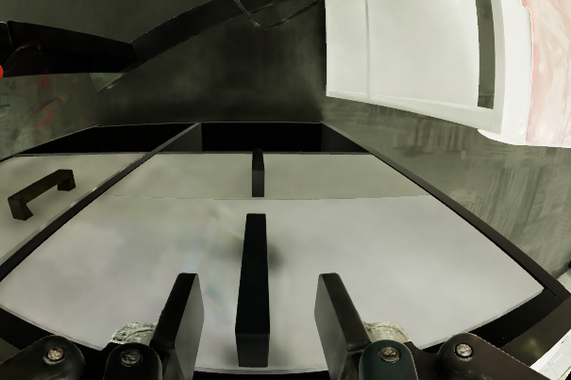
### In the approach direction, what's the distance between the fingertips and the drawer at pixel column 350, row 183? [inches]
7.2 inches.

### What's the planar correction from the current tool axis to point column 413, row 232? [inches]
Right: 4.6 inches, down: 0.6 inches.

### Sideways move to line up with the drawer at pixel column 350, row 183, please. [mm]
Right: 101 millimetres.

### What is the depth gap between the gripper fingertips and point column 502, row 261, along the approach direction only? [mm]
23 millimetres.

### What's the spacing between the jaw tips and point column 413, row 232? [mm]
142 millimetres.

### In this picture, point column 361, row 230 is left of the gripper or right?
Right.

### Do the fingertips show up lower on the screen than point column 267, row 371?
No.

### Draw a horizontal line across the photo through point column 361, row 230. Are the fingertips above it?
No.

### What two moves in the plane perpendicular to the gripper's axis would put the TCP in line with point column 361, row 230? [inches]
Right: 3.0 inches, down: 0.5 inches.

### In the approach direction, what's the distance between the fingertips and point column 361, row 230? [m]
0.087 metres.

